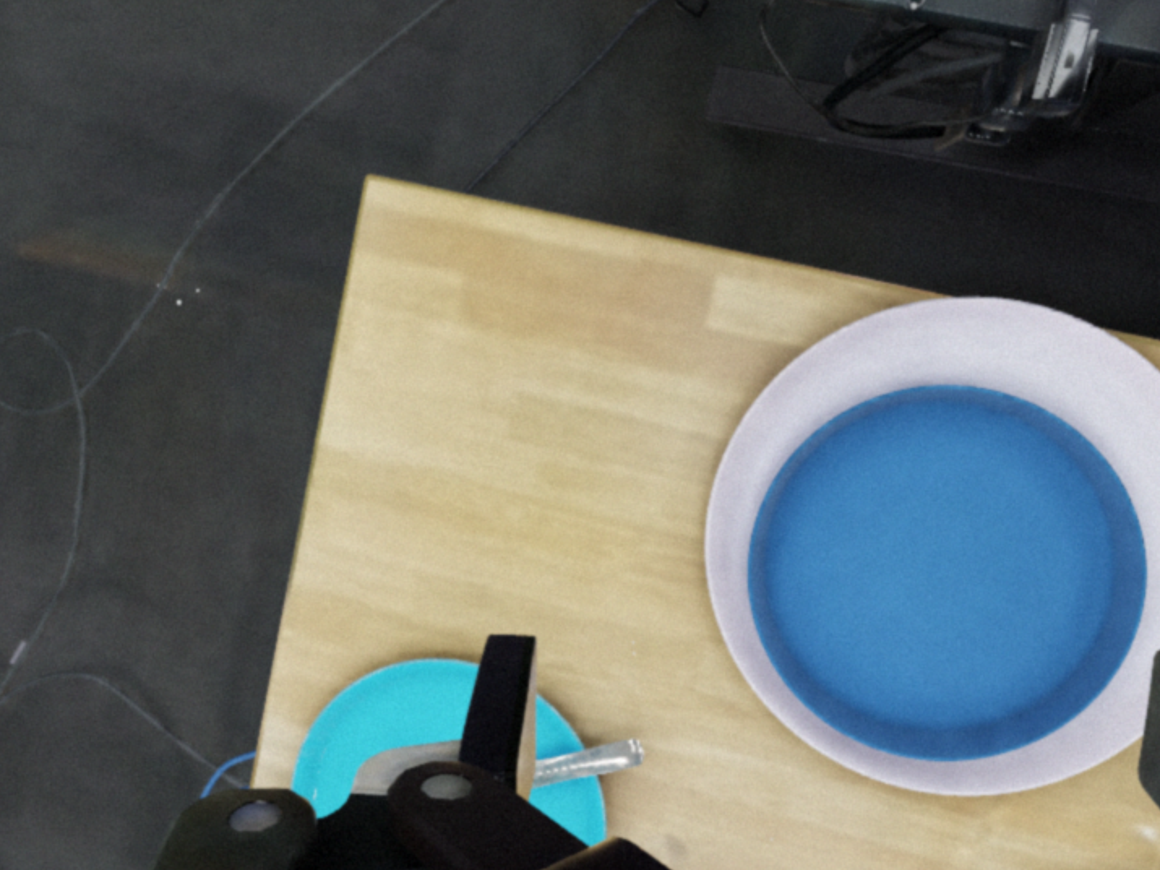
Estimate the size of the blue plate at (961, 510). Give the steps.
Actual span ≈ 18.6 cm
Edges: (748, 572), (1147, 572)
Apparent span = 1147 - 748 = 399 px
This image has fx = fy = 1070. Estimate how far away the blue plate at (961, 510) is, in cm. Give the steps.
Depth = focal length · actual span / apparent span = 1070 · 18.6 / 399 = 49.9 cm
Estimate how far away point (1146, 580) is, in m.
0.503
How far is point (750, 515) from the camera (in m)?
0.552
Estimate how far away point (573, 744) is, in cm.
57.0
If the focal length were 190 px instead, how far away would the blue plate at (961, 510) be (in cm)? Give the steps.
Depth = focal length · actual span / apparent span = 190 · 18.6 / 399 = 8.9 cm
